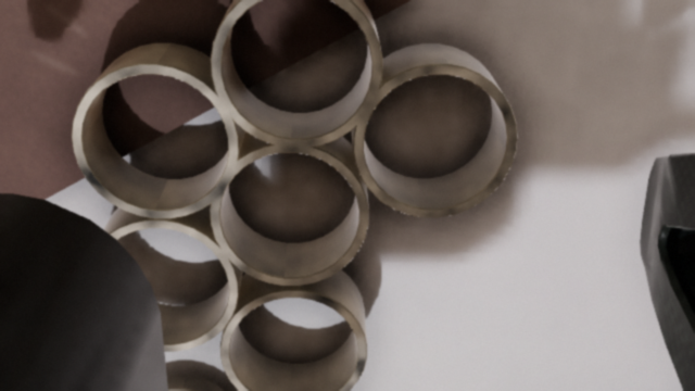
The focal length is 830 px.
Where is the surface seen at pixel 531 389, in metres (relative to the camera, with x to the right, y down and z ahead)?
(0.038, 0.040, 0.171)

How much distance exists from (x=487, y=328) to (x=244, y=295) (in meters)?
0.050

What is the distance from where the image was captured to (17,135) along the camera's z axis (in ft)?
0.484

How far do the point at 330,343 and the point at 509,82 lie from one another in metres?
0.063

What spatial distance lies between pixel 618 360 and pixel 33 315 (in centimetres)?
15.9

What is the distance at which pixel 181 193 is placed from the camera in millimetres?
144

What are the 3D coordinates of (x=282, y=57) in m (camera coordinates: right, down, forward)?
(-0.011, -0.024, 0.142)

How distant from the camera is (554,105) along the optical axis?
14.8cm

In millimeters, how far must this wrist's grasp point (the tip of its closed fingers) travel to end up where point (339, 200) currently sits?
42

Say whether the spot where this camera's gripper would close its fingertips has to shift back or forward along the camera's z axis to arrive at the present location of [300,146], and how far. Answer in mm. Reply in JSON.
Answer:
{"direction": "forward", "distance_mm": 21}

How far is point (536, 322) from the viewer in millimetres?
165

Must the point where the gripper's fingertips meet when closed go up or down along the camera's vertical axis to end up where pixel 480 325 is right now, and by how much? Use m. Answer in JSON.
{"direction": "down", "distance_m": 0.023}

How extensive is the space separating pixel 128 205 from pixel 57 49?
3.0 centimetres

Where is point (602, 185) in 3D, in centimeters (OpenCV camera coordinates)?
(4.7, -0.2, 15.4)

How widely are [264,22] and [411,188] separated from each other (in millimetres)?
38

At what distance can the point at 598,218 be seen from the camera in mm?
157

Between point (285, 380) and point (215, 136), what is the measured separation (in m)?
0.050

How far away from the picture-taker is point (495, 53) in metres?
0.145

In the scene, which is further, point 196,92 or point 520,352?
point 520,352

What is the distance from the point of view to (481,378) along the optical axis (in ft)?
0.559

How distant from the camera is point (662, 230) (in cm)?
10.5

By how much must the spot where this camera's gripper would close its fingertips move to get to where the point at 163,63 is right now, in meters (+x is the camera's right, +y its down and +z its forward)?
(-0.022, -0.024, 0.015)

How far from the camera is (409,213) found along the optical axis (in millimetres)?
140

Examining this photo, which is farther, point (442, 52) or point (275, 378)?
point (275, 378)
